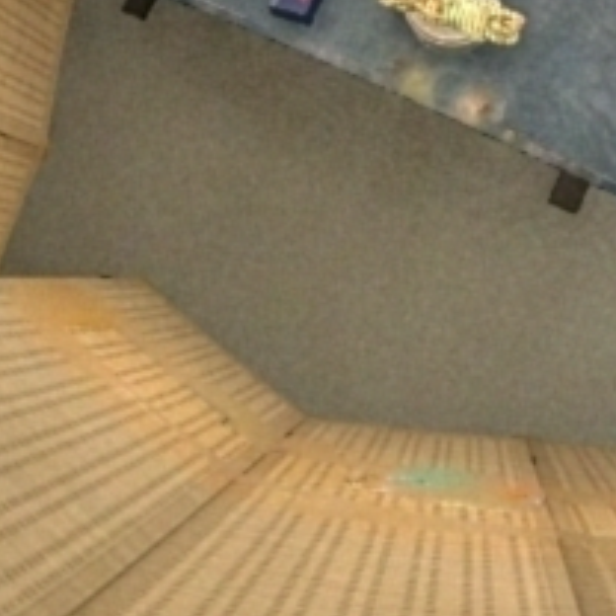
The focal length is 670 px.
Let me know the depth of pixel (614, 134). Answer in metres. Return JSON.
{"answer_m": 0.67}
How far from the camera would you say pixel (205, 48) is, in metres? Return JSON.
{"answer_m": 1.53}
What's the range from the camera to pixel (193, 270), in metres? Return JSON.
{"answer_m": 1.55}
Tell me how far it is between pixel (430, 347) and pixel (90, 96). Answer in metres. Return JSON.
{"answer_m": 1.05}
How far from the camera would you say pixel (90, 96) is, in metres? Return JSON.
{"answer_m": 1.60}
